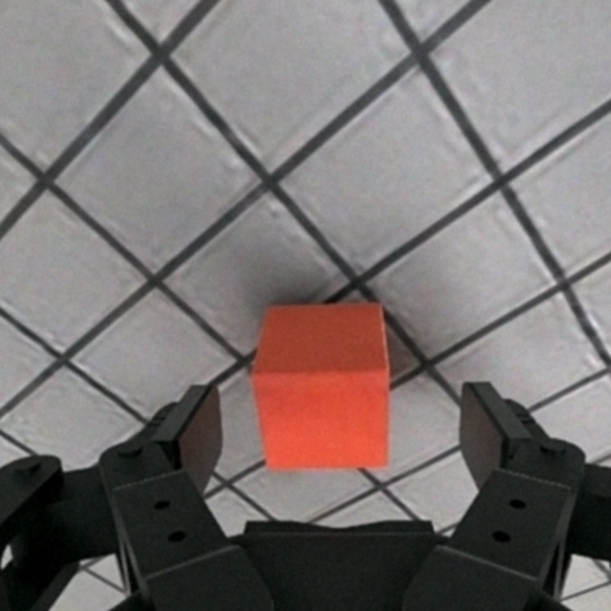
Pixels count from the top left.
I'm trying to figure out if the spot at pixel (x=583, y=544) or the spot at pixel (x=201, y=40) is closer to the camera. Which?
The spot at pixel (x=583, y=544)
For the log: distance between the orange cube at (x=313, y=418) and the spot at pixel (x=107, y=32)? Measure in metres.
0.105 meters
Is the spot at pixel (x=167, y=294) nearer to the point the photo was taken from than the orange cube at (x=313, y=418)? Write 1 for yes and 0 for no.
0
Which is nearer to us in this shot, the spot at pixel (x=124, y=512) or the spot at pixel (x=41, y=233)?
The spot at pixel (x=124, y=512)
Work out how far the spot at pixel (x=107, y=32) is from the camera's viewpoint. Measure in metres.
0.129 meters
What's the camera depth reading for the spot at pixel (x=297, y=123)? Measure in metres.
0.136 meters
